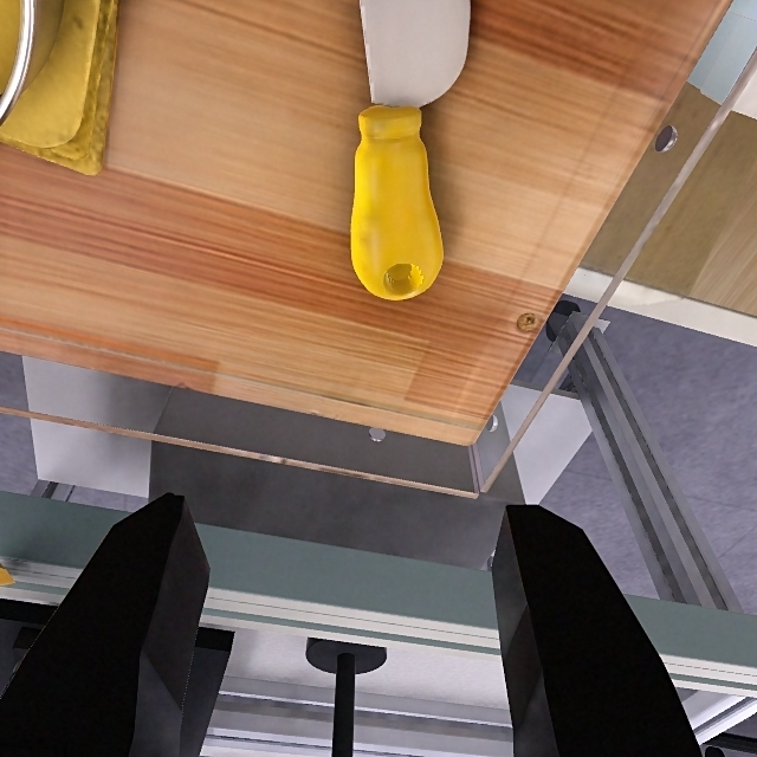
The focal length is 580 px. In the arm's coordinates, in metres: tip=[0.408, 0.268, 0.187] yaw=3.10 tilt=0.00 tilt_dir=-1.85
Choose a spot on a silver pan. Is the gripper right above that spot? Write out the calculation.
Silver pan: at (36, 44)
Where the gripper would land: (361, 279)
Offset right in the picture ≈ -0.070 m
Offset up in the picture ≈ 0.063 m
Picture right, in the arm's axes = (cos(yaw), sin(yaw)) = (cos(3.10), sin(3.10)) = (-0.999, 0.042)
Picture up, in the arm's axes = (-sin(yaw), cos(yaw)) = (-0.042, -0.999)
Move = offset right * picture right + offset up * picture up = -0.070 * (-0.999, 0.042) + 0.063 * (-0.042, -0.999) = (0.067, -0.066) m
Goal = tip + move = (0.408, 0.268) + (0.067, -0.066) = (0.475, 0.202) m
Length of the move = sqrt(0.067^2 + (-0.066)^2) = 0.094 m
Lined up (within 0.02 m)? 0.094 >= 0.02, so no
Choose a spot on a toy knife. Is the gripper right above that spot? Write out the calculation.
Toy knife: at (386, 196)
Where the gripper would land: (361, 279)
Offset right in the picture ≈ 0.007 m
Offset up in the picture ≈ 0.026 m
Picture right, in the arm's axes = (cos(yaw), sin(yaw)) = (cos(3.10), sin(3.10)) = (-0.999, 0.042)
Picture up, in the arm's axes = (-sin(yaw), cos(yaw)) = (-0.042, -0.999)
Move = offset right * picture right + offset up * picture up = 0.007 * (-0.999, 0.042) + 0.026 * (-0.042, -0.999) = (-0.008, -0.026) m
Goal = tip + move = (0.408, 0.268) + (-0.008, -0.026) = (0.400, 0.242) m
Length of the move = sqrt((-0.008)^2 + (-0.026)^2) = 0.027 m
Lined up (within 0.02 m)? 0.027 >= 0.02, so no
